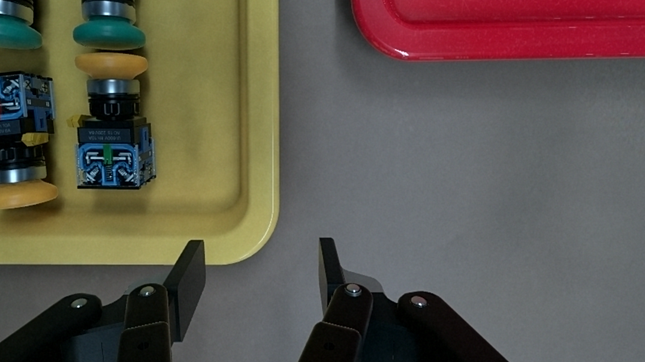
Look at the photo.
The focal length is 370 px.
1. sideways move needed to align with the spot at pixel (293, 300)?
0.015 metres to the right
2. Report the distance the spot at pixel (293, 300) lies ahead of the fingertips along the gripper's heading.
(1) 0.122 metres
(2) 0.046 metres
(3) 0.075 metres
(4) 0.200 metres
3
3. How much farther forward along the gripper's pointing direction is the spot at pixel (266, 68) than the fingertips?
(1) 0.058 metres
(2) 0.116 metres
1
